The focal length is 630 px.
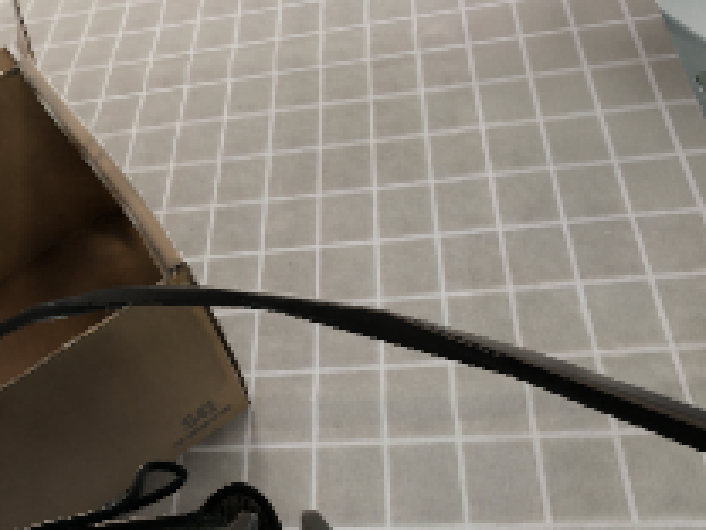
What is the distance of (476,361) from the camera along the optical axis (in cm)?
6.2

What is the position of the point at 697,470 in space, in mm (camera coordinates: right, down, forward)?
(164, 102, 309)

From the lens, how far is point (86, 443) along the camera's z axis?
0.916ft

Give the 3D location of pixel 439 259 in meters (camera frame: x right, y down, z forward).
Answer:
(0.051, 0.002, 0.409)

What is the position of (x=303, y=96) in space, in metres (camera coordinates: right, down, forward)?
(-0.044, -0.126, 0.528)

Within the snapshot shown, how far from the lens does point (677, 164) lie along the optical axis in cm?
43.7

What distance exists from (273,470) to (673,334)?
230mm

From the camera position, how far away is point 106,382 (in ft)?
0.867

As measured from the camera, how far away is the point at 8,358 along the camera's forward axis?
0.390m

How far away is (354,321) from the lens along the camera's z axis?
7.5cm

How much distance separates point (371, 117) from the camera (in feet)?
1.650

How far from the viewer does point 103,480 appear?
30.7cm

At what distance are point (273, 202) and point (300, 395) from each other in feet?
0.521

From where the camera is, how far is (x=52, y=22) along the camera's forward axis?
654mm
